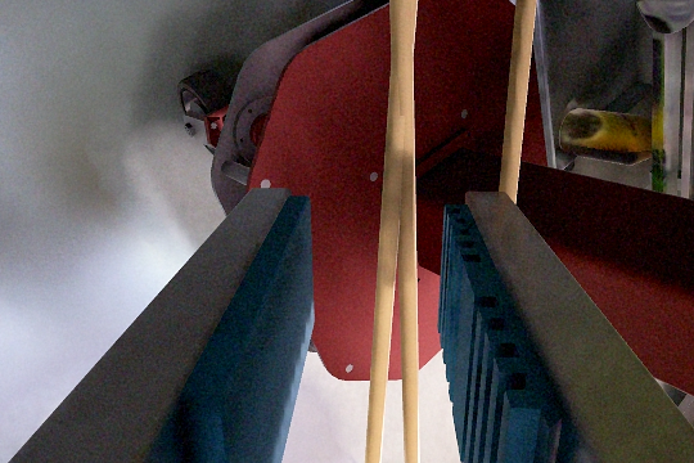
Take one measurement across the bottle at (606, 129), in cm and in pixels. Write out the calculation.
Real span ≈ 8.9 cm
Opposite edges: (603, 160), (608, 112)
Apparent span = √((608 - 603)² + (160 - 112)²) = 48 px
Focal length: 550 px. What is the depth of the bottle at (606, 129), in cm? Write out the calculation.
Distance = focal length × real span / apparent span = 550 × 8.9 / 48 = 102.0 cm
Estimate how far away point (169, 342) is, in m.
0.042
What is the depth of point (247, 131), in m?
0.669
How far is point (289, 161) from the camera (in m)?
0.620
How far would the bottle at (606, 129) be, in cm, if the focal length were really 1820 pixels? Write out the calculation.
Distance = focal length × real span / apparent span = 1820 × 8.9 / 48 = 337.5 cm
